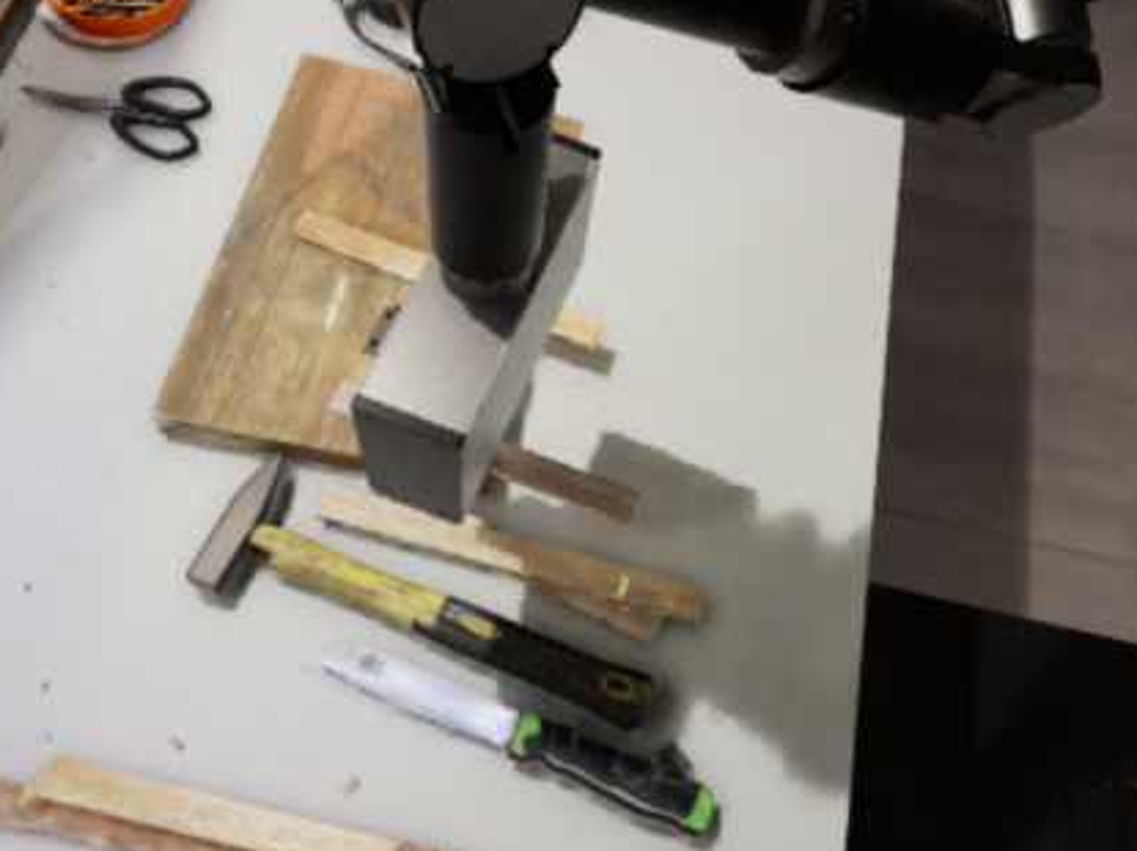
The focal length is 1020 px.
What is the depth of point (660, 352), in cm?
67.3
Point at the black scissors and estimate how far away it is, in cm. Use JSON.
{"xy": [144, 119], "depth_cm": 67.2}
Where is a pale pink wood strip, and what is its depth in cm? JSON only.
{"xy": [608, 506], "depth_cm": 55.6}
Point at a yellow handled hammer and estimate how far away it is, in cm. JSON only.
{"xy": [633, 687], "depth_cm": 56.0}
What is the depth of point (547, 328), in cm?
47.5
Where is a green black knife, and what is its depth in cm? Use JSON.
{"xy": [665, 800], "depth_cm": 54.3}
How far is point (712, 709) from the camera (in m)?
0.588
